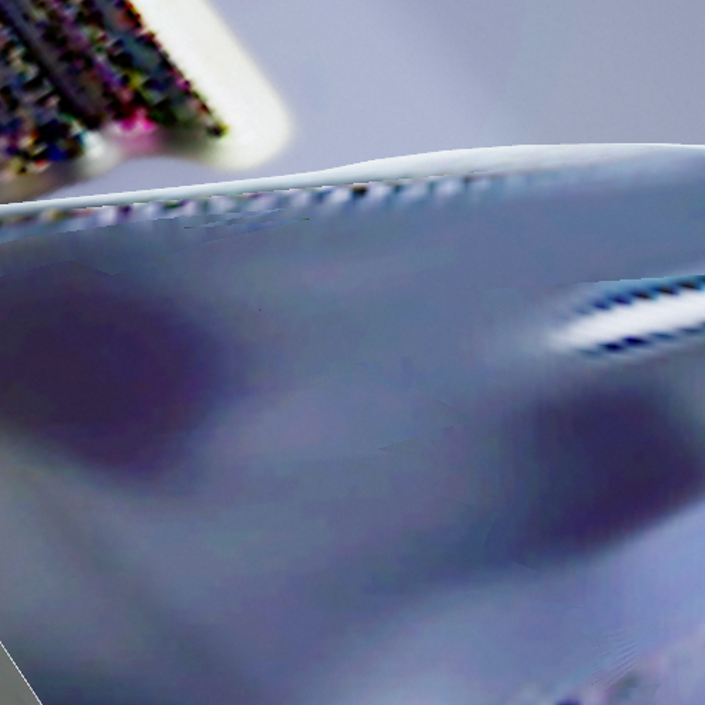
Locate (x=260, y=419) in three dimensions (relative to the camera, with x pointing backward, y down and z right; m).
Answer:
(-0.497, 0.013, -0.018)

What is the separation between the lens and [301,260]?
48.4 centimetres

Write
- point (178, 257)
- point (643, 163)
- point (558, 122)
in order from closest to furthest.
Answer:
point (643, 163)
point (178, 257)
point (558, 122)

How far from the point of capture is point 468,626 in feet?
1.65

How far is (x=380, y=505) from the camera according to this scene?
1.630 ft

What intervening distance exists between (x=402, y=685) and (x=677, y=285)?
105mm

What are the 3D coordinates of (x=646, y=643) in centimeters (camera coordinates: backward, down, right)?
(-50.6, 5.9, 5.9)

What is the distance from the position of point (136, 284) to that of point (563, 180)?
9.1 centimetres

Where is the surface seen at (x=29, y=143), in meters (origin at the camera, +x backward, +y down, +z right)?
(-0.730, -0.061, -0.094)

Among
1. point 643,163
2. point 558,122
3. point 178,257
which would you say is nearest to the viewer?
point 643,163

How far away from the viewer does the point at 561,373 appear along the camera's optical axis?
47.7 cm

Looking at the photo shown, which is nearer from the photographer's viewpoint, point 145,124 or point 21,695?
point 21,695

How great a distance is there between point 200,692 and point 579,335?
0.359ft

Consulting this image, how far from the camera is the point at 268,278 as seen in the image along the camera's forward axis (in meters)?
0.49

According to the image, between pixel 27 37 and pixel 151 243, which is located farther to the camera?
pixel 27 37

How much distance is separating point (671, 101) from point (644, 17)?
2.8 cm

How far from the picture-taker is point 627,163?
46.2cm

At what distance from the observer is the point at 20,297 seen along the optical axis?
1.668 ft

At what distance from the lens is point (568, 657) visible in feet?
1.66

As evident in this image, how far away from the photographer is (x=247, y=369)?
0.50 meters

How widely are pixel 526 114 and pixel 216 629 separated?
257 mm

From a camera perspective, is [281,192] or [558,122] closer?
[281,192]

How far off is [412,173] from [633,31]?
26.1cm
